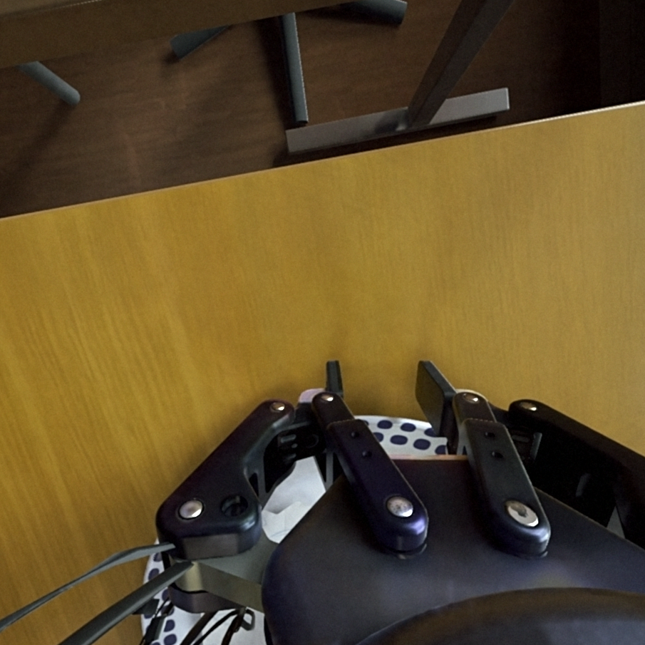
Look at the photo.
Which sits further from the lens, the surface at (556, 412) or the surface at (279, 507)?
Answer: The surface at (279, 507)
Tell me the distance from the viewpoint to the surface at (353, 267). Give it in m.
Answer: 0.173 m
Measure how far the surface at (9, 571) and the surface at (353, 267) are from each other. Give it in m.
Answer: 0.287 m
